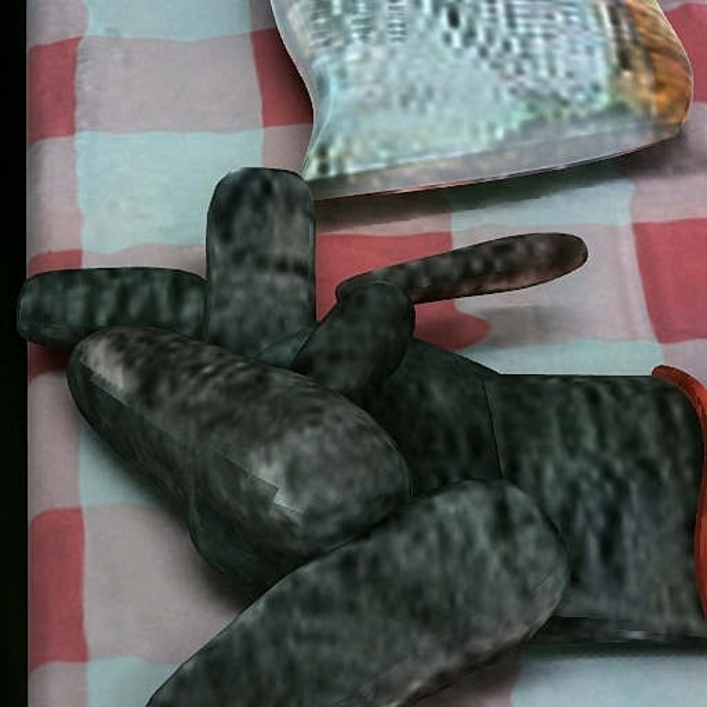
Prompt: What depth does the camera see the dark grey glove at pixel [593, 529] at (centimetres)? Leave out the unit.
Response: 46.7

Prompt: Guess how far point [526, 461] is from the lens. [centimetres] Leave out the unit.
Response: 47.6

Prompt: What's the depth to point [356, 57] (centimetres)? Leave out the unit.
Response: 57.2

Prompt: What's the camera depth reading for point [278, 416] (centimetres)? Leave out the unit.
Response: 46.2

